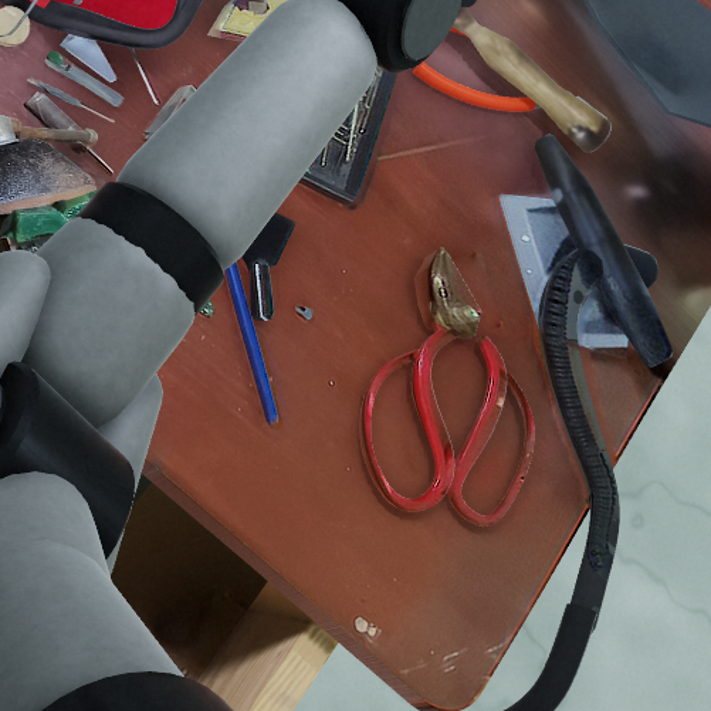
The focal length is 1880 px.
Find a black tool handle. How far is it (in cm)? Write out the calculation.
Position in the image: (571, 188)
Edges: (542, 136), (661, 363)
Span in pixels = √((661 - 542)² + (363 - 136)²) = 256 px
Real span ≈ 15.8 cm
Distance = focal length · real span / span in pixels = 1880 · 15.8 / 256 = 116.0 cm
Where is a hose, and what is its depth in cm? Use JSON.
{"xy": [559, 308], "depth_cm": 113.0}
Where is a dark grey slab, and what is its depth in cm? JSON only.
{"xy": [660, 20], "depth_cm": 125.4}
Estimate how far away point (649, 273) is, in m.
1.177
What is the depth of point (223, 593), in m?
1.177
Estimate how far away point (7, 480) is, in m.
0.668
